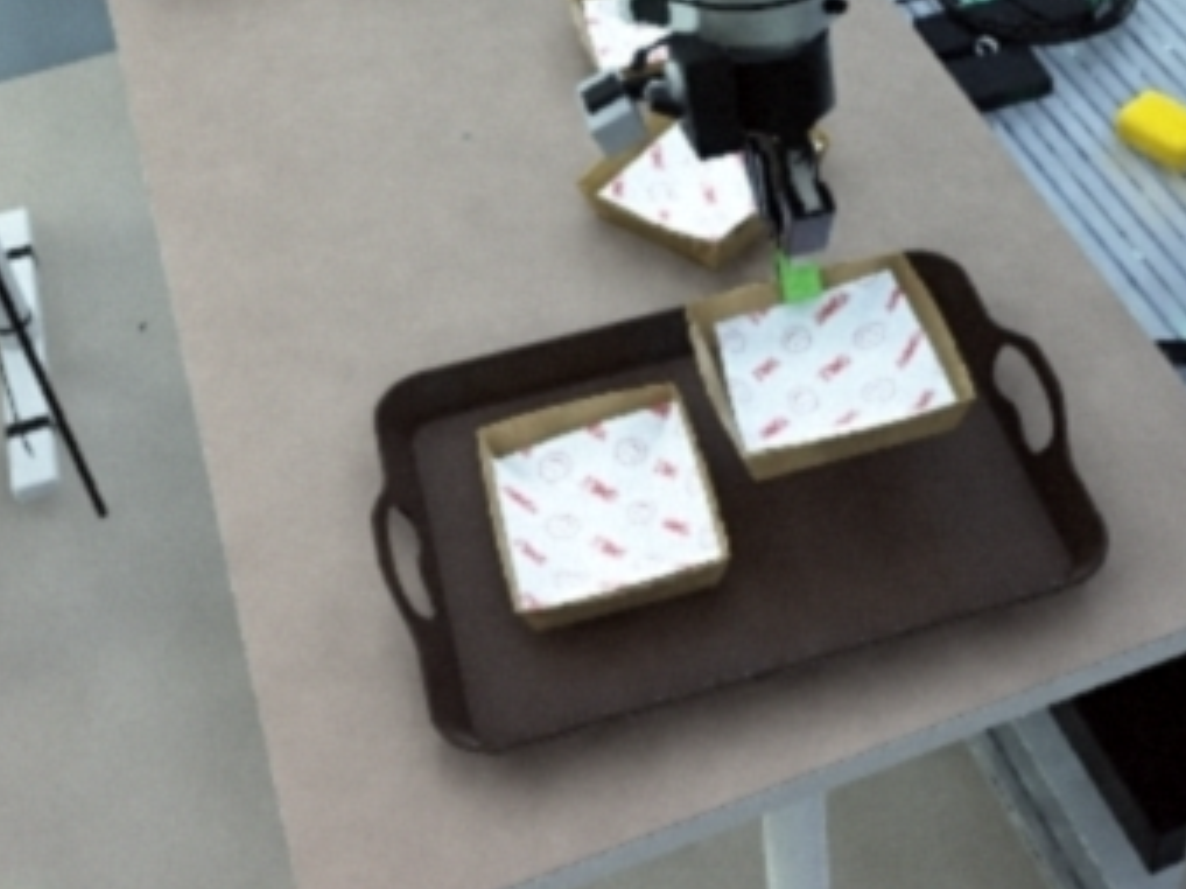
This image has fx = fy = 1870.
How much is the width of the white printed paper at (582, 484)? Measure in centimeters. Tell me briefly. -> About 11.9 cm.
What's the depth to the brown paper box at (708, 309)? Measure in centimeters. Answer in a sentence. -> I'd estimate 114.6 cm.
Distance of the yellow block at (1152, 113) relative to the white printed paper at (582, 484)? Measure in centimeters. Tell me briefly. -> Roughly 63.8 cm in a straight line.
